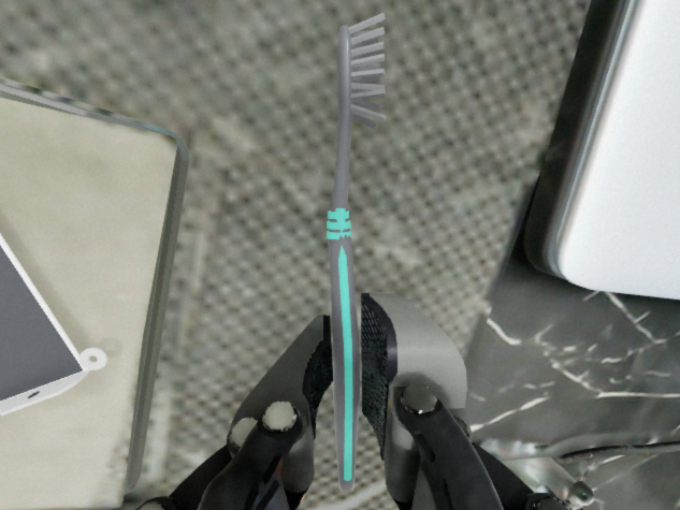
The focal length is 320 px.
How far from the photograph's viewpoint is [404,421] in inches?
2.77

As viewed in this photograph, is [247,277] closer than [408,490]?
No

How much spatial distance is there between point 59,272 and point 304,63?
0.100 meters

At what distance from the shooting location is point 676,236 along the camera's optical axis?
120mm

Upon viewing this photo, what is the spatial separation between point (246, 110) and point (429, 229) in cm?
7.9

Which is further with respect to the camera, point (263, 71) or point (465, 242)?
point (465, 242)

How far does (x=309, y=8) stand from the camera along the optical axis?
0.348 ft

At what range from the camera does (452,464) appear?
0.193 ft

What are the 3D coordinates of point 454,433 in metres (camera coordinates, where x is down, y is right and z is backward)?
(0.036, 0.023, -0.064)

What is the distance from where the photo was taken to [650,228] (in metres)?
0.117

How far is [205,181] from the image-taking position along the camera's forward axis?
0.111 m

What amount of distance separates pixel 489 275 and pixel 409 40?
0.310 ft

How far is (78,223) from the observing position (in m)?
0.095

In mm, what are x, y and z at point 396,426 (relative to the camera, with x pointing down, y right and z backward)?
(40, 13, -74)

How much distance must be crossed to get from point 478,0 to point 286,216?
0.099 metres

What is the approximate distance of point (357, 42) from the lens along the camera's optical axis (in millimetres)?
101

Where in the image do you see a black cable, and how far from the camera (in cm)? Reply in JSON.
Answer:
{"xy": [633, 451], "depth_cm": 17.0}
